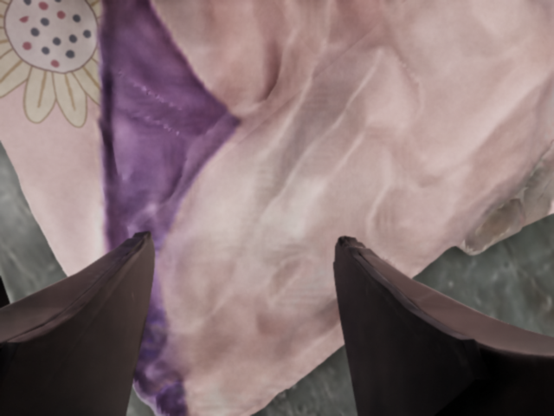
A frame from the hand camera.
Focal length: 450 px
Give me the depth of pixel (x=505, y=284). -> It's about 20.3 centimetres away.
Would you say pixel (x=479, y=127) lies more than 9 centimetres from where the camera is? True or false? -> true
What's the z-distance of pixel (x=164, y=153) from the camera? -> Depth: 17.8 centimetres.
Is it more than 8 centimetres from the camera to pixel (x=313, y=273)? True or false? -> true
Give me the direct distance from pixel (x=419, y=183) to pixel (x=299, y=43). -> The distance is about 7.7 centimetres.
Camera distance of pixel (x=419, y=183)? -> Depth: 19.3 centimetres.
distance from camera to pixel (x=155, y=78)? -> It's 17.2 centimetres away.
depth from camera for pixel (x=299, y=43) -> I'd estimate 18.4 centimetres.
